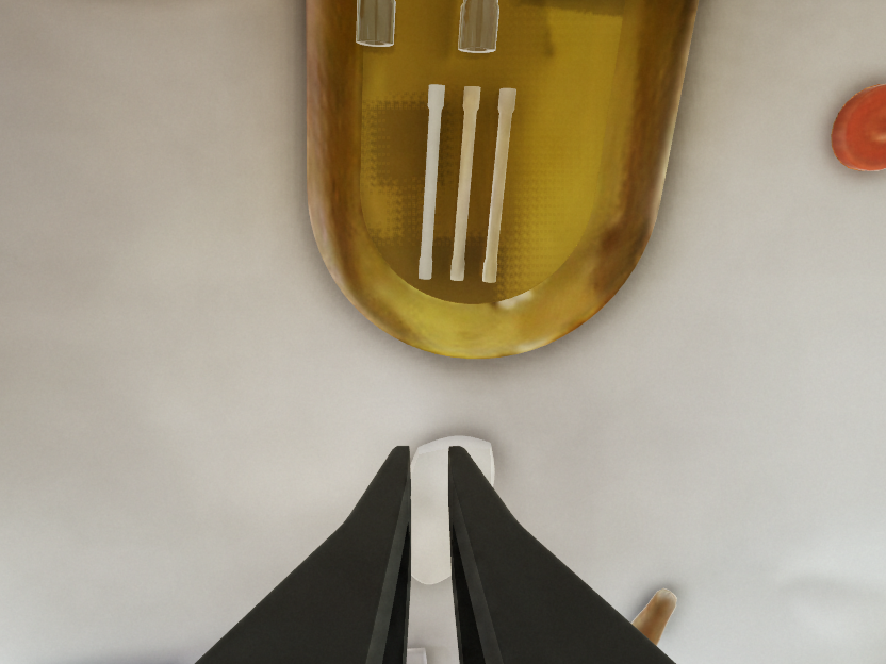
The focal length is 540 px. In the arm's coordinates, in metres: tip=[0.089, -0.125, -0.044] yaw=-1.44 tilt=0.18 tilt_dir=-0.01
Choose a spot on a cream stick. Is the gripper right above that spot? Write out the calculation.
Cream stick: pixel (505, 125)
Going straight down, the gripper lands at: (422, 369)
Offset right in the picture: about 0.022 m
Offset up in the picture: about 0.070 m
Picture right, in the arm's axes = (cos(yaw), sin(yaw)) = (cos(-1.44), sin(-1.44)) = (0.130, -0.991)
Picture up, in the arm's axes = (-sin(yaw), cos(yaw)) = (0.991, 0.130)
Move = offset right * picture right + offset up * picture up = 0.022 * (0.130, -0.991) + 0.070 * (0.991, 0.130) = (0.072, -0.013) m
Goal = tip + move = (0.089, -0.125) + (0.072, -0.013) = (0.161, -0.138) m
Distance to move = sqrt(0.072^2 + (-0.013)^2) = 0.073 m
Lined up (within 0.02 m)? 0.073 >= 0.02, so no
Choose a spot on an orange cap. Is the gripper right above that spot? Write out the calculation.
Orange cap: pixel (857, 140)
Going straight down, the gripper lands at: (422, 369)
Offset right in the picture: about 0.113 m
Offset up in the picture: about 0.063 m
Picture right, in the arm's axes = (cos(yaw), sin(yaw)) = (cos(-1.44), sin(-1.44)) = (0.130, -0.991)
Picture up, in the arm's axes = (-sin(yaw), cos(yaw)) = (0.991, 0.130)
Move = offset right * picture right + offset up * picture up = 0.113 * (0.130, -0.991) + 0.063 * (0.991, 0.130) = (0.077, -0.104) m
Goal = tip + move = (0.089, -0.125) + (0.077, -0.104) = (0.166, -0.229) m
Distance to move = sqrt(0.077^2 + (-0.104)^2) = 0.129 m
Lined up (within 0.02 m)? 0.129 >= 0.02, so no
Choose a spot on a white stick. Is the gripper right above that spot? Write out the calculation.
White stick: pixel (433, 158)
Going straight down, the gripper lands at: (422, 369)
Offset right in the picture: about 0.004 m
Offset up in the picture: about 0.062 m
Picture right, in the arm's axes = (cos(yaw), sin(yaw)) = (cos(-1.44), sin(-1.44)) = (0.130, -0.991)
Picture up, in the arm's axes = (-sin(yaw), cos(yaw)) = (0.991, 0.130)
Move = offset right * picture right + offset up * picture up = 0.004 * (0.130, -0.991) + 0.062 * (0.991, 0.130) = (0.062, 0.004) m
Goal = tip + move = (0.089, -0.125) + (0.062, 0.004) = (0.151, -0.121) m
Distance to move = sqrt(0.062^2 + 0.004^2) = 0.062 m
Lined up (within 0.02 m)? 0.062 >= 0.02, so no
